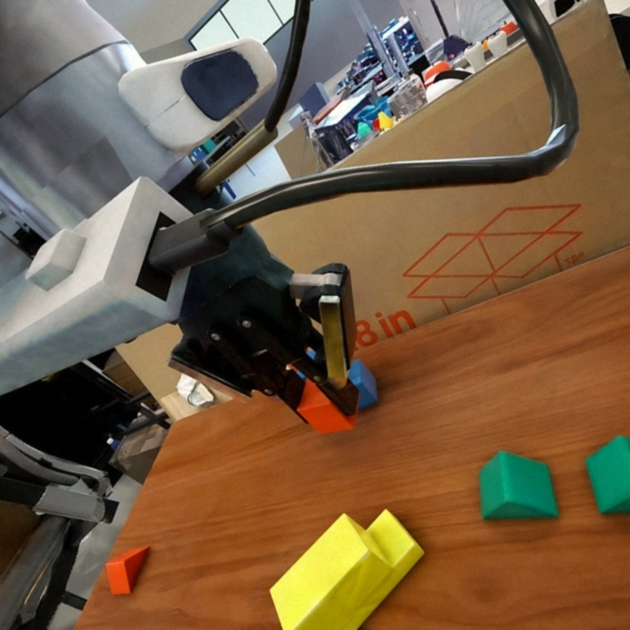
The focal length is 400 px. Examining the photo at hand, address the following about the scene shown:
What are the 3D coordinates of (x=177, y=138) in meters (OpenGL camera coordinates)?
(-0.056, 0.072, -0.165)

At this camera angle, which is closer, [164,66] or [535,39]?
[535,39]

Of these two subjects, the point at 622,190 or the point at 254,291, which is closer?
the point at 254,291

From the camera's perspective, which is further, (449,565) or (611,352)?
(611,352)

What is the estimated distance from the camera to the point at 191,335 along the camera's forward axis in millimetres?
248

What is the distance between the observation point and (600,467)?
20.7cm

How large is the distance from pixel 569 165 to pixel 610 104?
4.4cm

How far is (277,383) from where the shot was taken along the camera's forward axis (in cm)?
26.7

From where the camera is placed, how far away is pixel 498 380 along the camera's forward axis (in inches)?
11.42

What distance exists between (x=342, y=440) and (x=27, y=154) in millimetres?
283

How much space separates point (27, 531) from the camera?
1.006 metres

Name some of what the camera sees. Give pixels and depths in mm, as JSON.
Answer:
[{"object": "long yellow block", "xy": [398, 557], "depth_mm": 229}, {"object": "green triangular block", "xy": [531, 490], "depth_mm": 217}]

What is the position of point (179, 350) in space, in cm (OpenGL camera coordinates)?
(-8.6, -2.2, -25.6)

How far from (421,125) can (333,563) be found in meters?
0.317

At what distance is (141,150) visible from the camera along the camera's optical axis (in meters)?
0.158

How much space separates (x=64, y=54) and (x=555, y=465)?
29.9 centimetres

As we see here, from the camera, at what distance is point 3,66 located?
0.441 ft

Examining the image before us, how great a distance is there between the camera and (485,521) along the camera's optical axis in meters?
0.230
